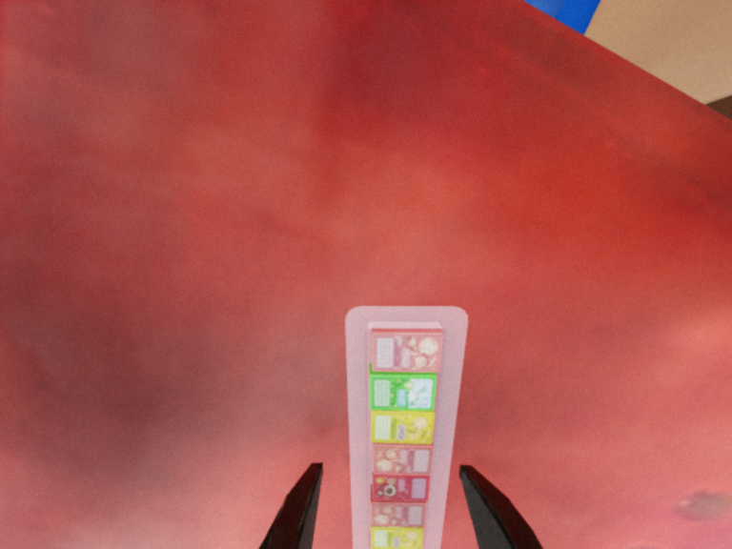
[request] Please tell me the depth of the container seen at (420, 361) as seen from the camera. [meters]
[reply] 0.082 m
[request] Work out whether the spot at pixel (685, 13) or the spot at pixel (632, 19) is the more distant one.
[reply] The spot at pixel (632, 19)
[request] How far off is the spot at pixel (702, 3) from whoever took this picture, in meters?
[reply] 0.106 m
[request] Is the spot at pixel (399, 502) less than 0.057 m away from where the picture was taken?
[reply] No
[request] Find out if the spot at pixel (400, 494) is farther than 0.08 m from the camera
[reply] Yes
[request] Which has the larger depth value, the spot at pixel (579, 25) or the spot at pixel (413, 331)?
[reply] The spot at pixel (579, 25)
